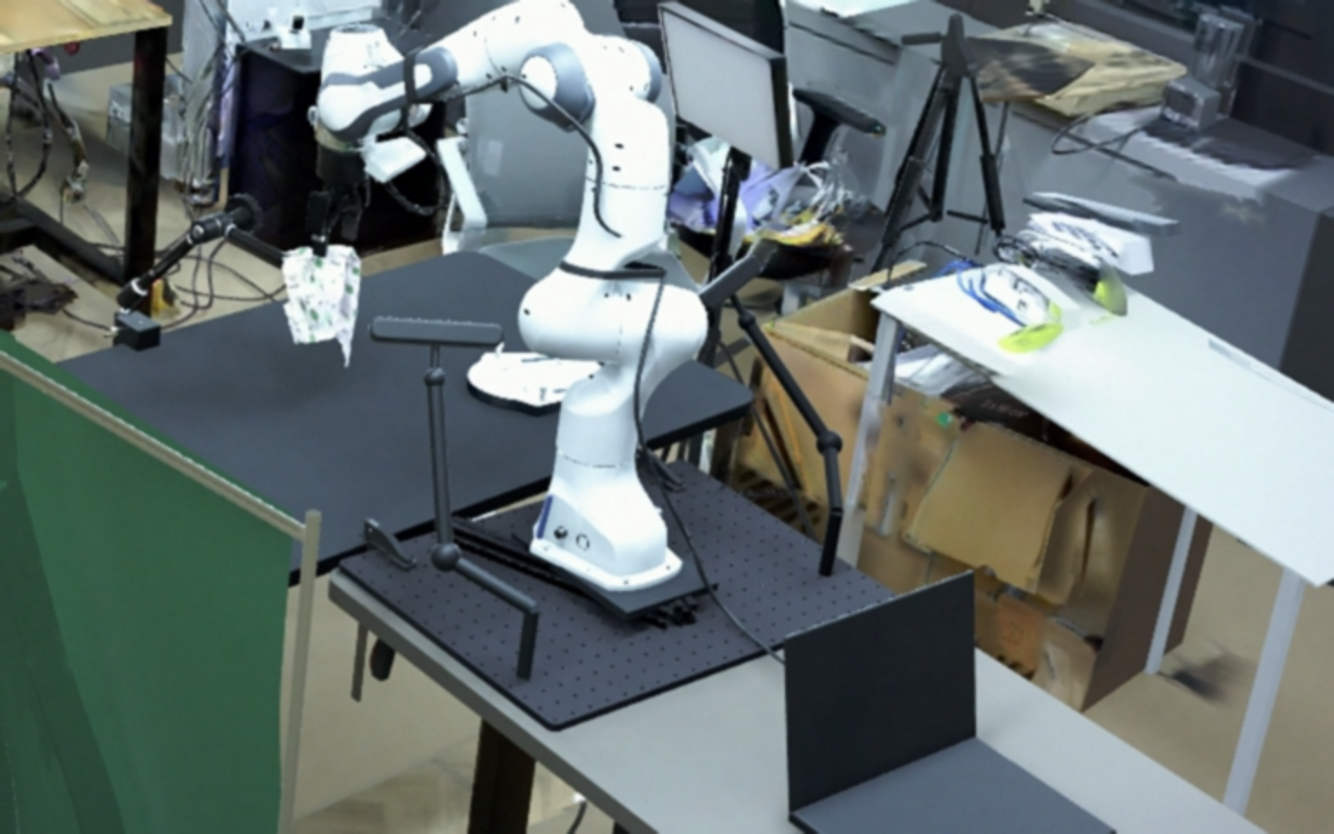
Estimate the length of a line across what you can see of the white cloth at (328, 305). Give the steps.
Physical size: about 10.7 cm
Edge pixels: (284, 305), (356, 305)
Apparent size = 356 - 284 = 72 px
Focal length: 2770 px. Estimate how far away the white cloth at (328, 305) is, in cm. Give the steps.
Distance = focal length * physical size / apparent size = 2770 * 10.7 / 72 = 411.7 cm
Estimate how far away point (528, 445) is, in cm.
421.6
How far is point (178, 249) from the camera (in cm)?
424.3
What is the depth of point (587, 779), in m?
3.452
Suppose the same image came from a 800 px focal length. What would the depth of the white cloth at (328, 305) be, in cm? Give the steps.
Distance = focal length * physical size / apparent size = 800 * 10.7 / 72 = 118.9 cm
